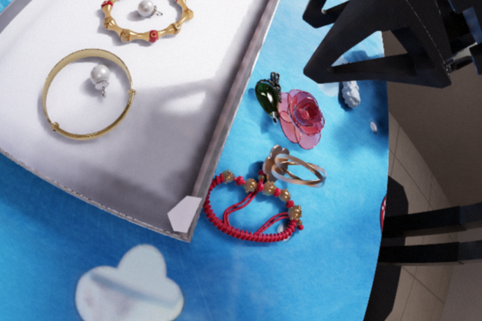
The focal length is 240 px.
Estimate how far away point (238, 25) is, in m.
0.195
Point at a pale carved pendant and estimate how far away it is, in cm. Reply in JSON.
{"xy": [352, 94], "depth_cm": 22.8}
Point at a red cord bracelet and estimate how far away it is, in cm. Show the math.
Position in the image: (266, 188)
Edge pixels: (252, 241), (253, 179)
Span in pixels = sqrt((253 - 252)^2 + (241 - 179)^2) = 62 px
Actual span ≈ 4.0 cm
Depth = focal length * actual span / span in pixels = 240 * 4.0 / 62 = 15.5 cm
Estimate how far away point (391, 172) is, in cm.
130.4
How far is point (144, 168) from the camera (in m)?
0.130
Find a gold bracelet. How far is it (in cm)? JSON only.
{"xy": [185, 13], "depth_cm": 16.4}
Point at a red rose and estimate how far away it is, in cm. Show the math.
Position in the image: (296, 109)
Edge pixels: (291, 89), (311, 148)
Span in pixels = sqrt((311 - 291)^2 + (148 - 89)^2) = 62 px
Actual span ≈ 5.1 cm
Depth = focal length * actual span / span in pixels = 240 * 5.1 / 62 = 19.7 cm
